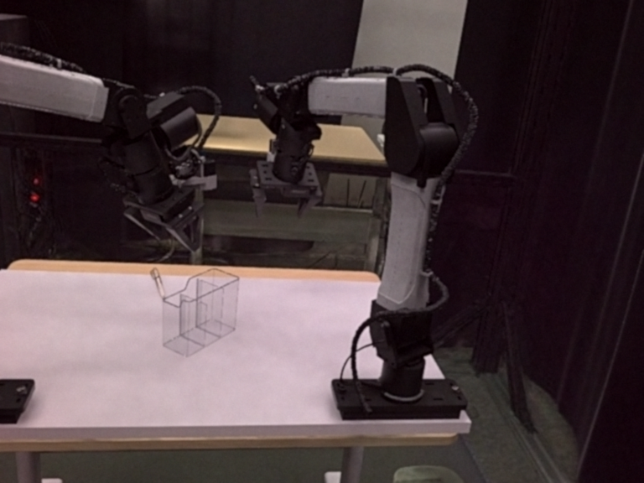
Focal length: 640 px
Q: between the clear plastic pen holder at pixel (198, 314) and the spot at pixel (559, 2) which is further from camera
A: The spot at pixel (559, 2)
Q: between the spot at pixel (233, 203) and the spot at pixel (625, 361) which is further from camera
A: The spot at pixel (233, 203)
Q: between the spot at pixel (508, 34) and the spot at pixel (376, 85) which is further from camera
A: The spot at pixel (508, 34)
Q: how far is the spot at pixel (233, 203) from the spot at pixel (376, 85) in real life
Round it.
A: 1.8 m
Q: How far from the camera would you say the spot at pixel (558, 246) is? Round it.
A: 2.2 m
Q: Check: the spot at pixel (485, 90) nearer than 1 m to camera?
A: No
